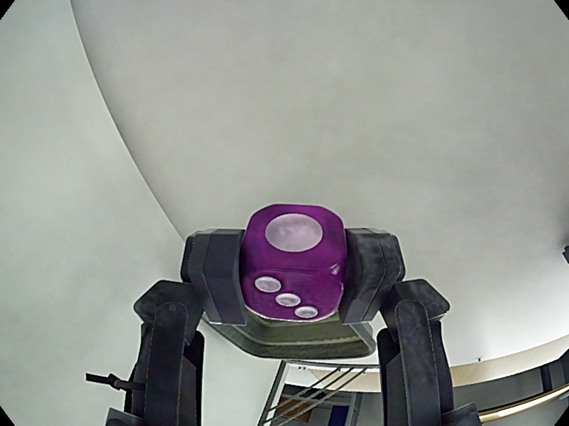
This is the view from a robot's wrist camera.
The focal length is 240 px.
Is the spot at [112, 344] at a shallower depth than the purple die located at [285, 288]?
no
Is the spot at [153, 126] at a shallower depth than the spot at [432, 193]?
no
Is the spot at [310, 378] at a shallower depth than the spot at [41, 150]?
no
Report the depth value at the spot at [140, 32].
It's about 12.9 cm away.
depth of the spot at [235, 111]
Roughly 15.4 cm.
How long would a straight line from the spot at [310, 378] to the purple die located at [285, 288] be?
approx 58.2 cm
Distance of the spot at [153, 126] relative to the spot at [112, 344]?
It comes to 20.5 cm.
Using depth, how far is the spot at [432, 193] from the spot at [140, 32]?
Roughly 26.1 cm.
